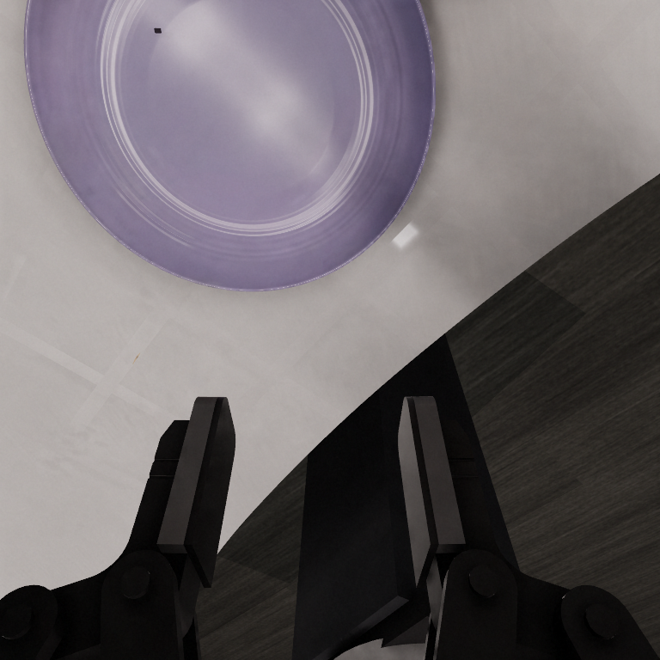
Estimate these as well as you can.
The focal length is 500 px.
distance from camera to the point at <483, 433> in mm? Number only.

1335

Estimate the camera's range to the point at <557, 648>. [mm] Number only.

85

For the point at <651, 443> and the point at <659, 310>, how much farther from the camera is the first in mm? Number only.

216

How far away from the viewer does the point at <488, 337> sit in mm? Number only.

1171

